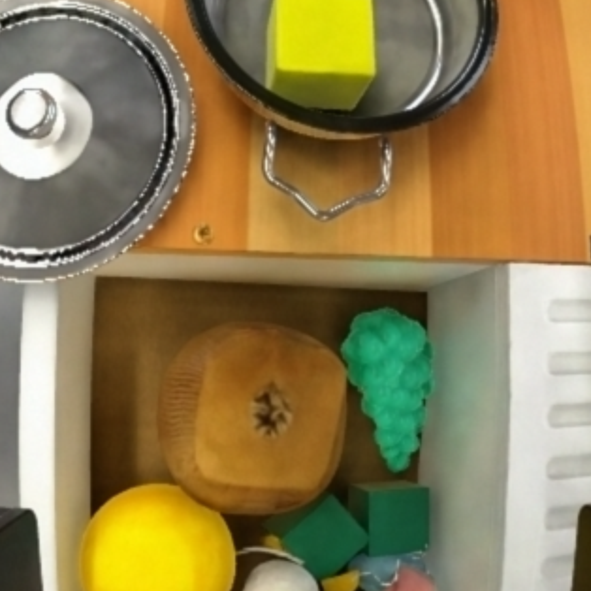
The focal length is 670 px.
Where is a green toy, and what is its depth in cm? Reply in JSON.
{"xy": [384, 377], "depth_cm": 27.5}
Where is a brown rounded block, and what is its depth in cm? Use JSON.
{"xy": [275, 435], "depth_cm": 23.5}
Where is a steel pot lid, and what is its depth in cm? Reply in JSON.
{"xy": [108, 102], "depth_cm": 20.4}
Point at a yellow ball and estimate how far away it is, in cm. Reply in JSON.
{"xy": [136, 556], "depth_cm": 21.5}
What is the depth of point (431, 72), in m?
0.223
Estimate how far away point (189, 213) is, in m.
0.205
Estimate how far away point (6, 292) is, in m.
0.742
